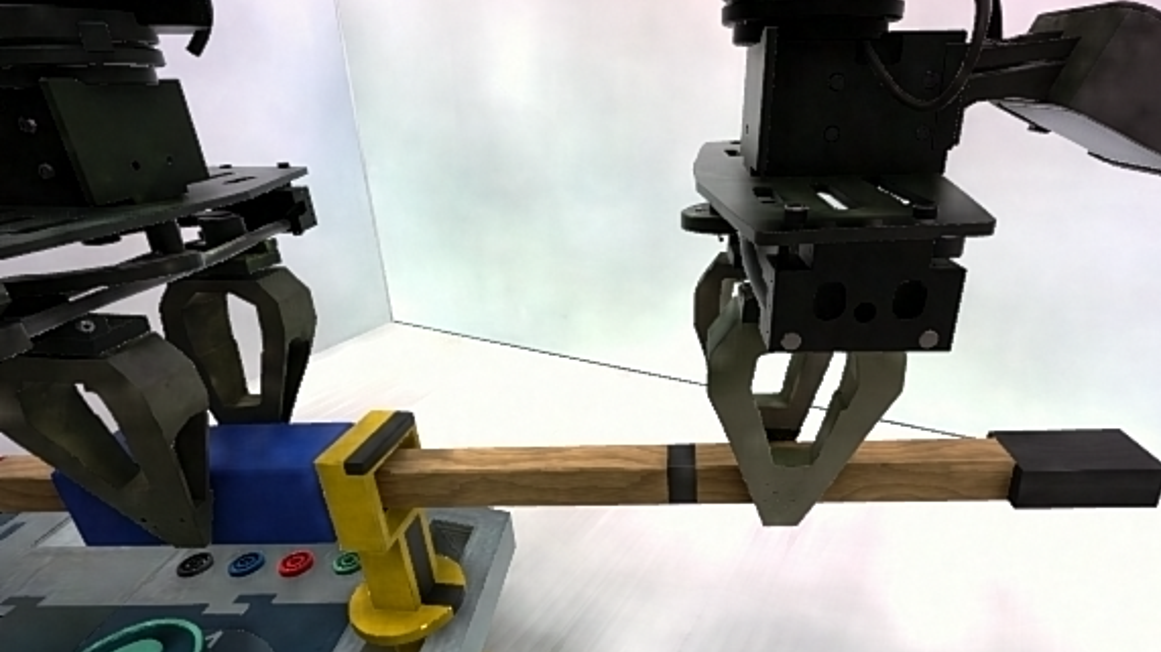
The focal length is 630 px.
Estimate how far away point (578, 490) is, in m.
0.220
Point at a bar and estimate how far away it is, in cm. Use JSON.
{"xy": [1033, 472], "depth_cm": 20.3}
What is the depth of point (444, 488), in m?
0.222
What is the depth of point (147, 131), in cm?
18.7
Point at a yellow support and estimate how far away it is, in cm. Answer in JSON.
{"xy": [425, 579], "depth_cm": 24.9}
